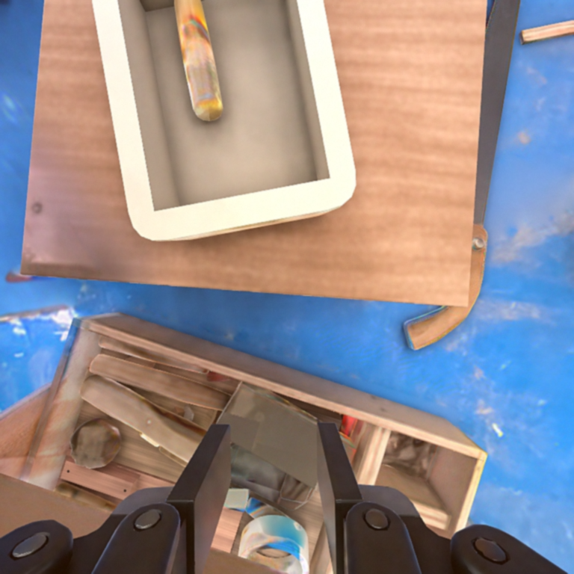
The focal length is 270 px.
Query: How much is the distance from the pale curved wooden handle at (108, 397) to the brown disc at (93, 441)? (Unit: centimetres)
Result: ~6.9 centimeters
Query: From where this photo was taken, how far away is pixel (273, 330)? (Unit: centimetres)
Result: ~37.2 centimeters
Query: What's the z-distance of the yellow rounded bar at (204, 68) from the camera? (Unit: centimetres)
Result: ~14.9 centimeters
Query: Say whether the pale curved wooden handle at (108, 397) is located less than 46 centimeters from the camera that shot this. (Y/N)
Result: Y
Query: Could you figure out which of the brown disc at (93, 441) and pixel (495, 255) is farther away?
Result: pixel (495, 255)
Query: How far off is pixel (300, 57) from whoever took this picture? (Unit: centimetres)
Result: ~14.7 centimeters
